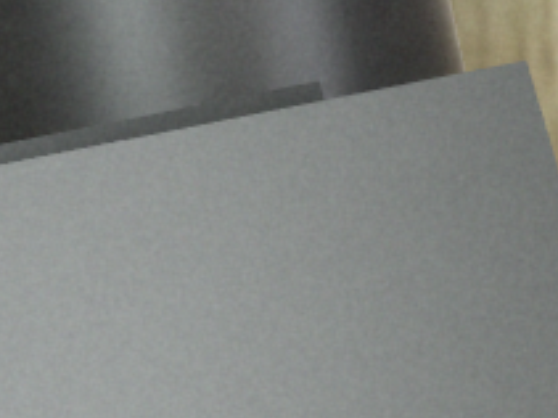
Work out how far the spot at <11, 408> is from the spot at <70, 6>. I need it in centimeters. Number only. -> 8.3
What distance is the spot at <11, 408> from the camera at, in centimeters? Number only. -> 9.8
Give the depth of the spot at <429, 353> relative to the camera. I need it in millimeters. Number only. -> 98
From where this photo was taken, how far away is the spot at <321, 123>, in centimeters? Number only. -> 10.5
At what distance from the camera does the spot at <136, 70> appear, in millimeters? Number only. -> 174
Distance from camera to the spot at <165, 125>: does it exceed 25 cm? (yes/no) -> no
